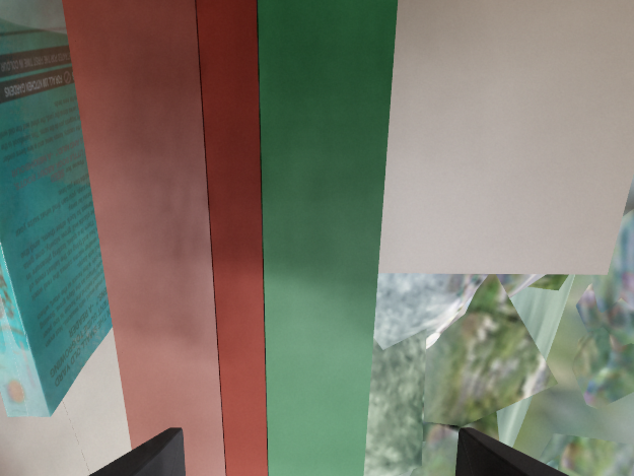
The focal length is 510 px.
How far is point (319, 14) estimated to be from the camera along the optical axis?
0.10 m

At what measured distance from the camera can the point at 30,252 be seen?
28.3 centimetres

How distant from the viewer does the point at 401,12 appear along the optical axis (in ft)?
0.84

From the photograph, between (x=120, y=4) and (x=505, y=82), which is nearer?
(x=120, y=4)

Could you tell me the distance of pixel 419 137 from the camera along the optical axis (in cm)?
28.3

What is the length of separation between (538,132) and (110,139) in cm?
24.3

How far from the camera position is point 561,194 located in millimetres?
299

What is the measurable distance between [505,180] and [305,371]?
0.668 feet

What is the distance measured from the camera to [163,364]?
5.32 inches

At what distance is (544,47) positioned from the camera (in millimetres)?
266

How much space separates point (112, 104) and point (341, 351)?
0.268 ft

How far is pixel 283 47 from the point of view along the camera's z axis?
105 millimetres

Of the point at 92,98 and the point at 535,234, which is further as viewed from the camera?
the point at 535,234

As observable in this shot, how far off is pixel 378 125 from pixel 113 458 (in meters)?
0.67

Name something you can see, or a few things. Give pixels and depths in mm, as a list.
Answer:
- green book (344, 97): 109 mm

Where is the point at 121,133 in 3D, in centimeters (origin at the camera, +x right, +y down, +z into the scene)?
(-4.3, -2.3, 11.1)

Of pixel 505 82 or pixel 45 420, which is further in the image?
pixel 45 420

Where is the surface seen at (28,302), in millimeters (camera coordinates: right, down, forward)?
(-161, 36, 282)
